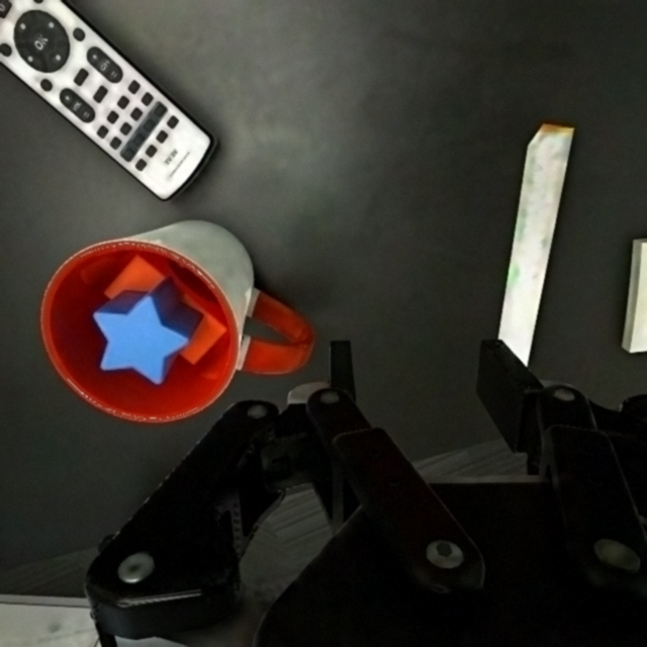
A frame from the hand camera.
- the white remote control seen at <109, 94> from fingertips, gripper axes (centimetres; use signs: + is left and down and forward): [+15, -10, +14]
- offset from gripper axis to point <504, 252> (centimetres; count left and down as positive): [-9, +0]
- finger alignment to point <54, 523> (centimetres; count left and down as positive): [+26, +23]
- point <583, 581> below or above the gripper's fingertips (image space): below
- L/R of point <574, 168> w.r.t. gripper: right
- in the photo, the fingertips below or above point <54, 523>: above
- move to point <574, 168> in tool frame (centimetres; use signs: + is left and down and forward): [-12, -5, +16]
